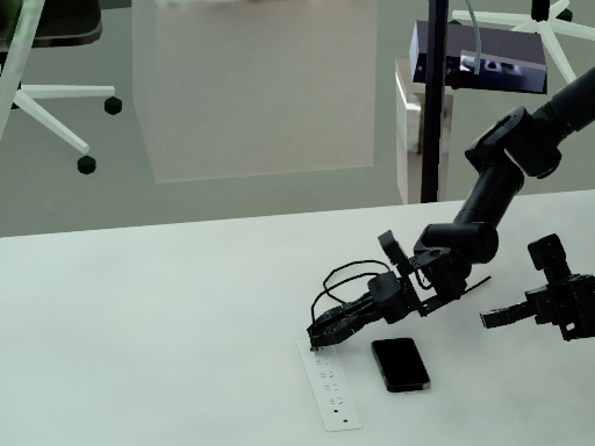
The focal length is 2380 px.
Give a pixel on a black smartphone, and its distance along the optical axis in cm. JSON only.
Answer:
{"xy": [401, 368], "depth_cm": 417.4}

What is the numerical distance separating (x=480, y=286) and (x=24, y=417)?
3.021 feet

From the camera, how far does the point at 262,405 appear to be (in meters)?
4.096

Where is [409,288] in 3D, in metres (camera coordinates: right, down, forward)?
(0.197, 0.115, 4.180)

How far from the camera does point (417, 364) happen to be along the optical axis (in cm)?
418.8

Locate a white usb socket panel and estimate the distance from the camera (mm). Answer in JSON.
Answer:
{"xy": [325, 376], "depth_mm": 4170}

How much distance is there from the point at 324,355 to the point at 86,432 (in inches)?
18.50

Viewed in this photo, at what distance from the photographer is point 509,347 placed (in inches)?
167.86

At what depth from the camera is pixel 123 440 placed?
157.59 inches

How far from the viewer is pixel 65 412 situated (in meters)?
4.073

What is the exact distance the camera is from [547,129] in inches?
172.35

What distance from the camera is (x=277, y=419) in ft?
13.322

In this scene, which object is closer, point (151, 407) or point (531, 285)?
point (151, 407)

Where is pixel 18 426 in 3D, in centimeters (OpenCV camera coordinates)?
(-47.5, 34.6, 403.5)

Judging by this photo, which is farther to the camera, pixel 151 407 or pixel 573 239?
pixel 573 239

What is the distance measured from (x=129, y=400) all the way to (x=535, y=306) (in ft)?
2.409

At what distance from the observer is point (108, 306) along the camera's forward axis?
437.3cm

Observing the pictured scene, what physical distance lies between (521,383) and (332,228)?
62.9 cm
